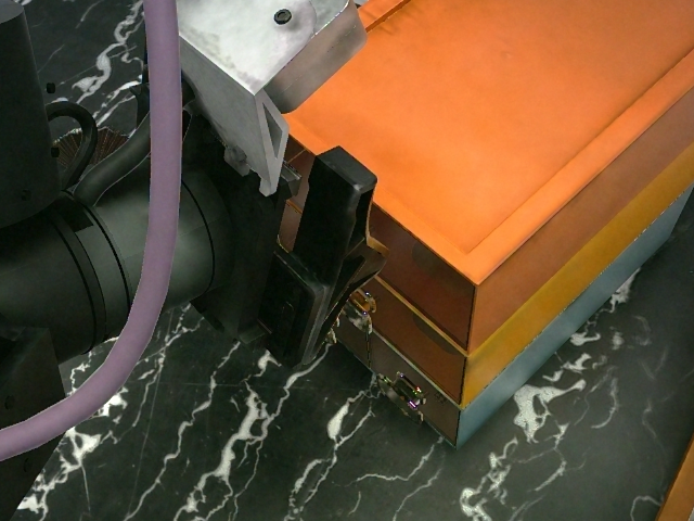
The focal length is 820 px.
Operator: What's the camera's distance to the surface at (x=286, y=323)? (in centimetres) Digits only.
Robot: 33.3
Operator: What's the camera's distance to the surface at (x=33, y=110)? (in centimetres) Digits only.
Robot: 23.6
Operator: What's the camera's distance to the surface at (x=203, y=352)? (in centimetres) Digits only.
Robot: 59.4
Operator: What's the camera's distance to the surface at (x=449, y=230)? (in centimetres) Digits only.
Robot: 37.4
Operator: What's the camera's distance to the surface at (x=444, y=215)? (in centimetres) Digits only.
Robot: 37.8
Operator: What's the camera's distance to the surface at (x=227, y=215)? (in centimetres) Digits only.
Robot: 30.1
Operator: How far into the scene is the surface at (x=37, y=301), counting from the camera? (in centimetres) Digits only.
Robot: 25.4
